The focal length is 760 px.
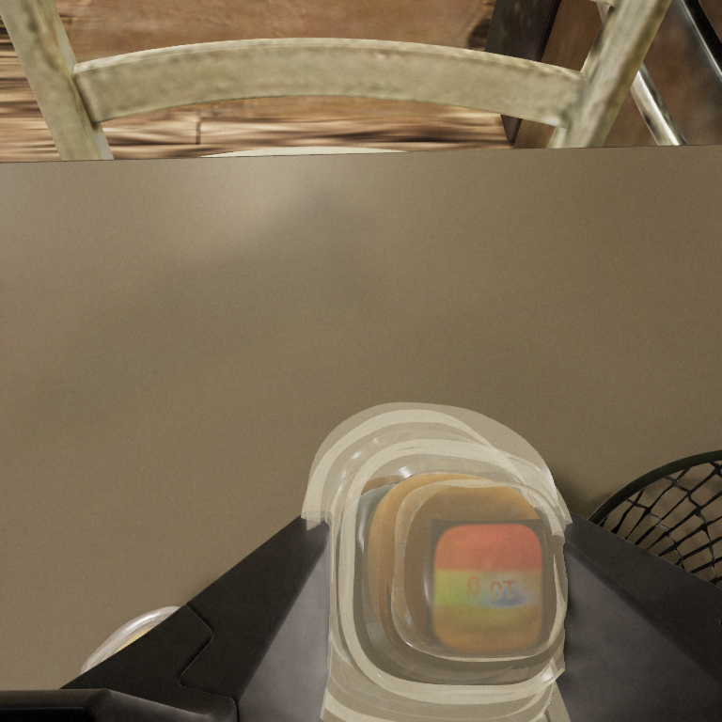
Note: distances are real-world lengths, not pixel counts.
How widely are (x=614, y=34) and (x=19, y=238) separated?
41.7cm

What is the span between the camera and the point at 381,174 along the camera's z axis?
39.4cm

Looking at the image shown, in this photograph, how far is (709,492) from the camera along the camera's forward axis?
31.1 centimetres

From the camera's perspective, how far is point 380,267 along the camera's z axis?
0.36 metres

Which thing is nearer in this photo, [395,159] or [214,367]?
[214,367]

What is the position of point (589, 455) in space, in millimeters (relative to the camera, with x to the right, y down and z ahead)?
(95, 39, 316)

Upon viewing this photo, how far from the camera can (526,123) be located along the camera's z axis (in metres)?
1.54

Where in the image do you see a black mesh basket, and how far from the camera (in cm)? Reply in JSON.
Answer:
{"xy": [609, 504], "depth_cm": 18.7}

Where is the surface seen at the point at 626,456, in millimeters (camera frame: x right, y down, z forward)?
(110, 40, 317)

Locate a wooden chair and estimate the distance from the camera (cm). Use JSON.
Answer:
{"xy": [282, 69], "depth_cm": 56.8}

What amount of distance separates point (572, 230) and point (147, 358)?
215 mm

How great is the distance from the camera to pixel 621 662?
0.252 ft

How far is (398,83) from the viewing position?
585mm

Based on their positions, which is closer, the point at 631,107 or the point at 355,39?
the point at 355,39

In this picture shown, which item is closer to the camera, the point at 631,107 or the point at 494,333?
the point at 494,333

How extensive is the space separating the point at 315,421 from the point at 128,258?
4.77 inches

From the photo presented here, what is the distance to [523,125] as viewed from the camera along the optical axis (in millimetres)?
1574

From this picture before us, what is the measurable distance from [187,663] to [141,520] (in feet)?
0.78

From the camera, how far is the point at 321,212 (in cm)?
37.7
